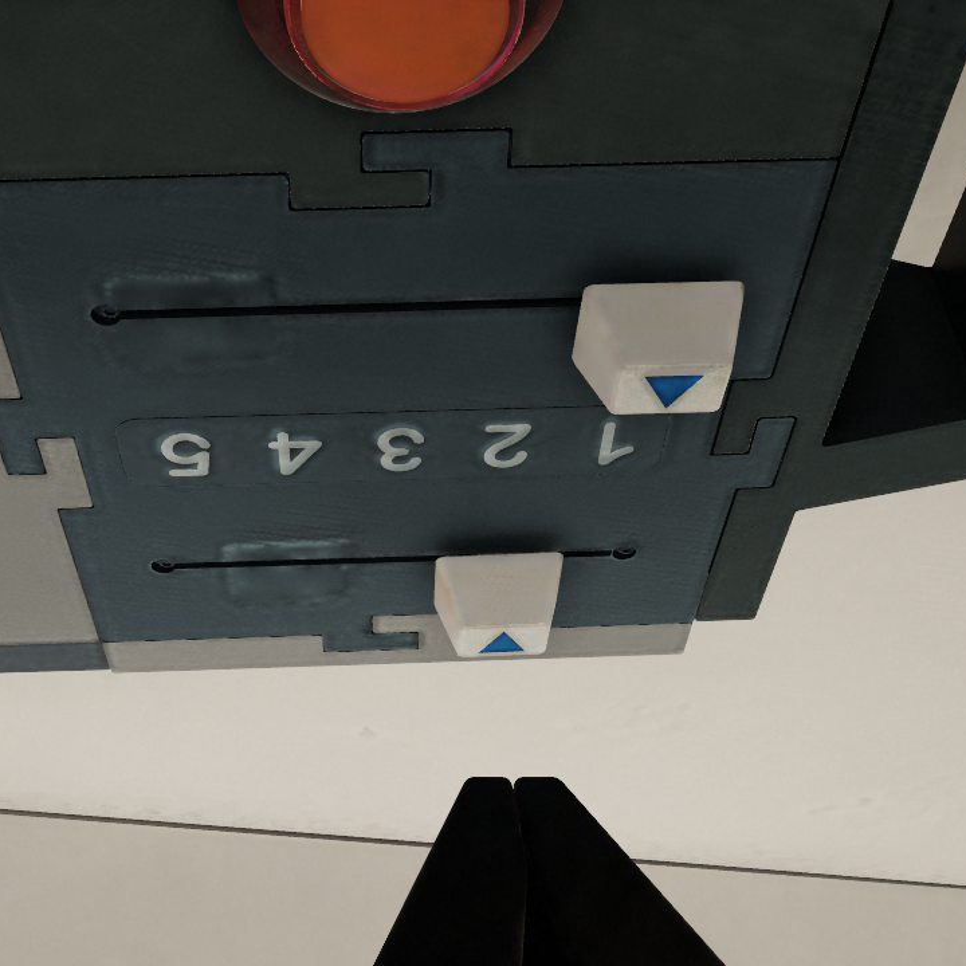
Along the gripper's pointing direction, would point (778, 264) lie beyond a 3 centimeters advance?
yes
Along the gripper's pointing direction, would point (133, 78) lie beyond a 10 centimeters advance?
no
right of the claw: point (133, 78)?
no
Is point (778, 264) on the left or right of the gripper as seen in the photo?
right
